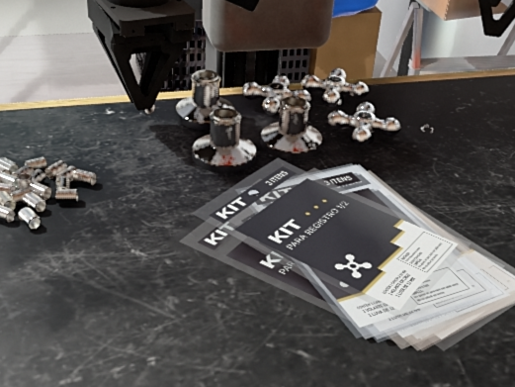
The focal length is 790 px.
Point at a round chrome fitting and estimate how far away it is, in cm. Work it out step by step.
Pixel: (208, 94)
Opposite edges: (178, 121), (219, 86)
Size in pixels = sqrt((219 - 178)^2 + (121 - 86)^2) = 54 px
Real size ≈ 5.1 cm
Depth = focal length * real size / size in pixels = 790 * 5.1 / 54 = 74.6 cm
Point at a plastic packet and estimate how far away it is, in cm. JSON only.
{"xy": [299, 203], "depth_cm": 62.6}
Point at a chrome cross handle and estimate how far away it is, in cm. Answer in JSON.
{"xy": [362, 134], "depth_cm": 70.3}
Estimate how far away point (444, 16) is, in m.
1.94
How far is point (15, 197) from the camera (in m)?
0.61
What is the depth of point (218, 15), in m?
1.02
